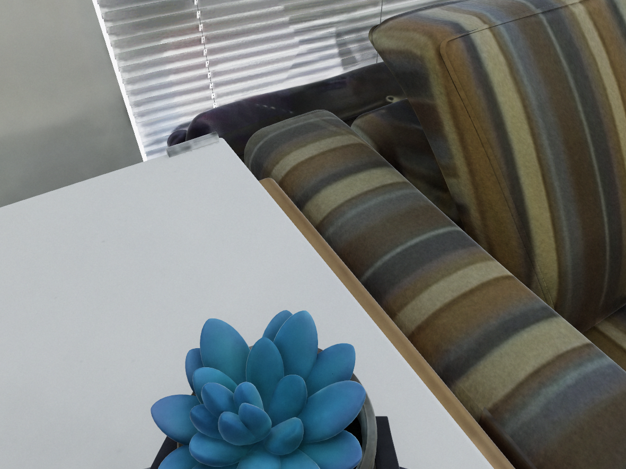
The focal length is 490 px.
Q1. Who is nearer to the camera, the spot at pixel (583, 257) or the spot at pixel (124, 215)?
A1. the spot at pixel (124, 215)

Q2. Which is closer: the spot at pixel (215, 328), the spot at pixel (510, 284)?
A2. the spot at pixel (215, 328)

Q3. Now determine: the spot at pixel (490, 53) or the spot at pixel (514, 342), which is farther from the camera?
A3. the spot at pixel (490, 53)

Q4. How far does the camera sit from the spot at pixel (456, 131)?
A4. 436mm

